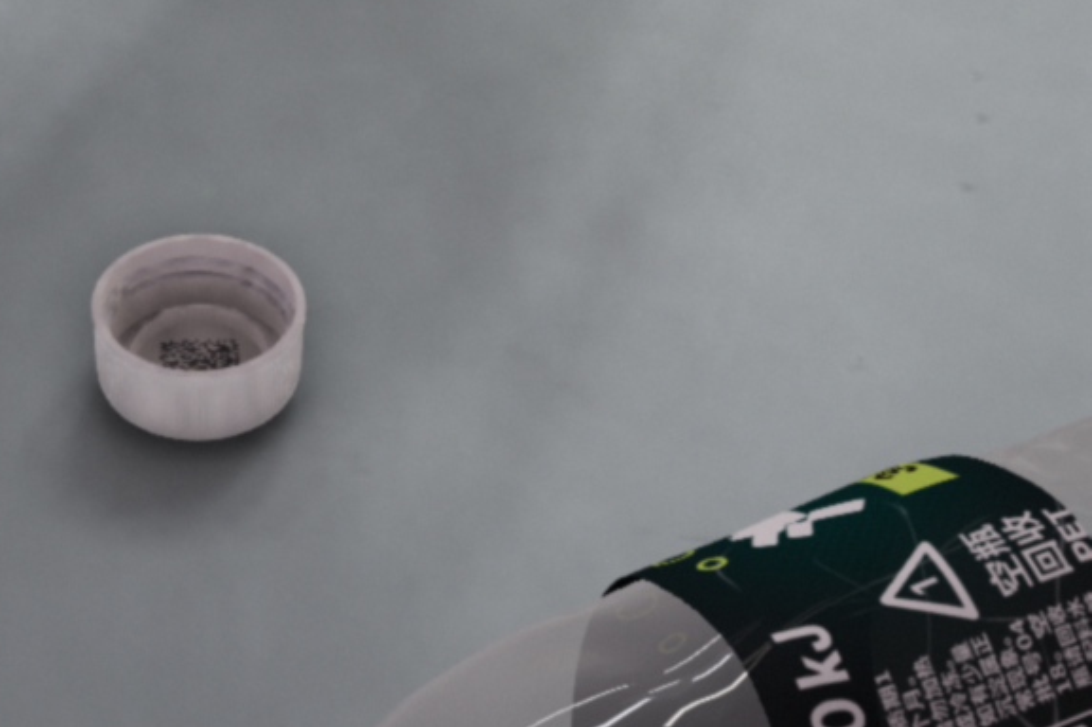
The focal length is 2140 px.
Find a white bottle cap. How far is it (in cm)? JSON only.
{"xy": [209, 315], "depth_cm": 31.8}
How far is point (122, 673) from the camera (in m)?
0.271
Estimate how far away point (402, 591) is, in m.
0.285
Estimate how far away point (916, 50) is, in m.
0.391
